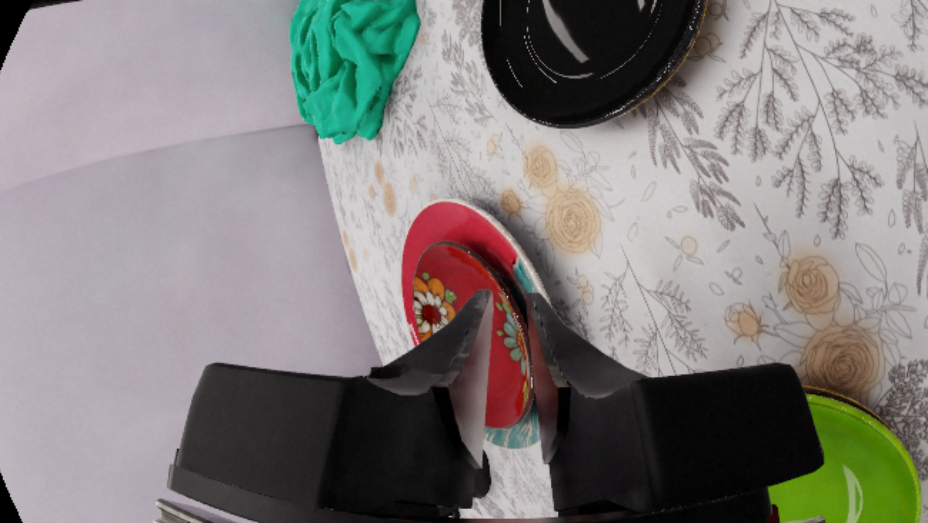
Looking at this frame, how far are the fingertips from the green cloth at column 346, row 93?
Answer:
13.0 inches
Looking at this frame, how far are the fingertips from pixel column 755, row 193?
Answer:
4.6 inches
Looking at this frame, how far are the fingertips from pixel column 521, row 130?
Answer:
5.7 inches
